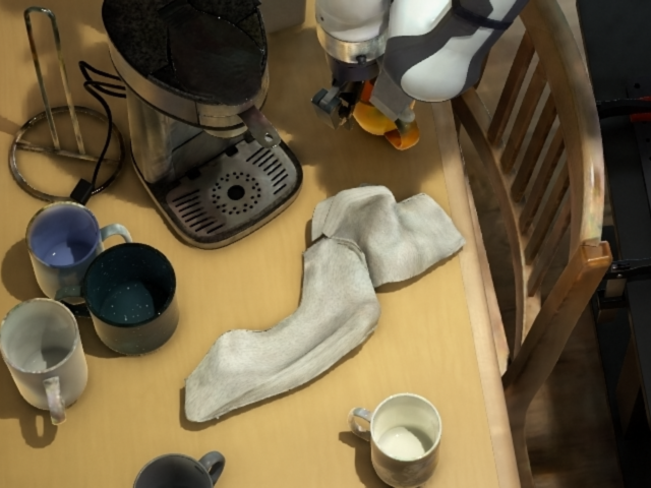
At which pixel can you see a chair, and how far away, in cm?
(545,331), 249.5 cm

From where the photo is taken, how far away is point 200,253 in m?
2.462

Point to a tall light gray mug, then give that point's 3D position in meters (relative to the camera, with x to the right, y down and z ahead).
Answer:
(31, 338), at (-0.334, 0.107, 2.366)

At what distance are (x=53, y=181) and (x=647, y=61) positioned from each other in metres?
0.739

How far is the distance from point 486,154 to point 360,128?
11.70 inches

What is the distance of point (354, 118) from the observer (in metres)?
2.541

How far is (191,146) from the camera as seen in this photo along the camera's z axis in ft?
7.989

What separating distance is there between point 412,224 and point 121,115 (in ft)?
1.292

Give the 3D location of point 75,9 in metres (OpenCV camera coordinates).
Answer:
(-0.314, -0.294, 2.619)

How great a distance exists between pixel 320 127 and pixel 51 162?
32.9 cm

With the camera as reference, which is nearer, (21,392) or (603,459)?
(21,392)

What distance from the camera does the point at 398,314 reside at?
242.2cm

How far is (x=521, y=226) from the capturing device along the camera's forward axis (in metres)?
2.697

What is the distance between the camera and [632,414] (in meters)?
2.973

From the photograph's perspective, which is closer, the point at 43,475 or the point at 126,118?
the point at 43,475

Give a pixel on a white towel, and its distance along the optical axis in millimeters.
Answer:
(355, 235), 2445 millimeters

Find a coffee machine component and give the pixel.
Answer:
[256,127]

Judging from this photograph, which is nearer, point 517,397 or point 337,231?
point 337,231

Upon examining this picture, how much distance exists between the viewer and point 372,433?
2.256 meters

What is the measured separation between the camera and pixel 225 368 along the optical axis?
234.5cm

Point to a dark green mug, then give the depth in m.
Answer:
(130, 324), 2.321 m

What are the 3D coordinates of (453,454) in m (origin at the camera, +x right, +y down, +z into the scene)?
(0.143, 0.237, 2.343)
